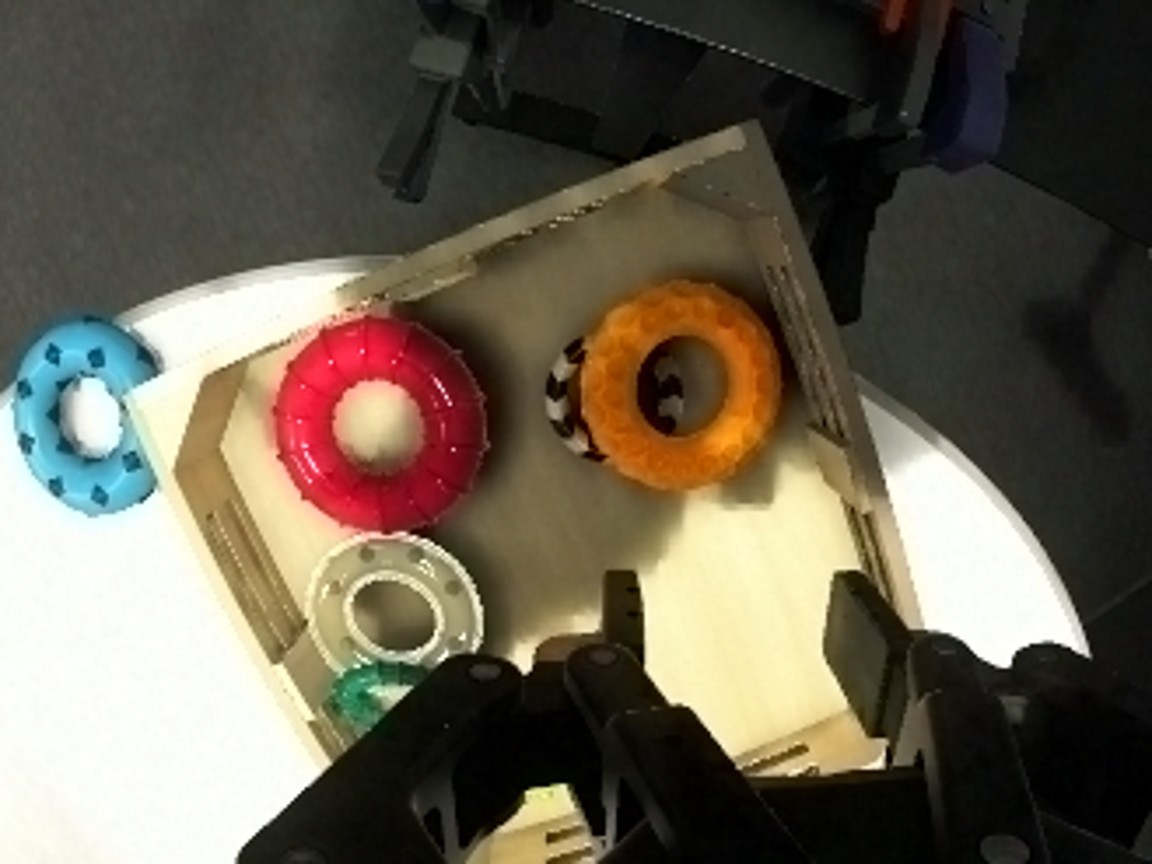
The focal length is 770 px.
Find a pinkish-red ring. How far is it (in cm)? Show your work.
Position in the image: (316, 480)
Endpoints: (364, 316), (394, 531)
Span in pixels = √((394 − 364)² + (531 − 316)²) = 217 px
Actual span ≈ 9.2 cm
Distance from the camera = focal length × actual span ÷ span in pixels = 770 × 9.2 ÷ 217 = 32.6 cm
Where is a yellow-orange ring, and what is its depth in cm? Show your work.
Position in the image: (614, 358)
Endpoints: (681, 279), (681, 488)
Span in pixels = 488 − 279 = 209 px
Actual span ≈ 8.6 cm
Distance from the camera = focal length × actual span ÷ span in pixels = 770 × 8.6 ÷ 209 = 31.7 cm
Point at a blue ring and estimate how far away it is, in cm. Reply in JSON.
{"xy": [78, 477], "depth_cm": 31.1}
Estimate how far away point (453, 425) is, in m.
0.309
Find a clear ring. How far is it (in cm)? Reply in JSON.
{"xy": [383, 554], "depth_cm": 32.1}
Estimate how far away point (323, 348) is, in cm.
30.2
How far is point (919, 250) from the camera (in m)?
1.414
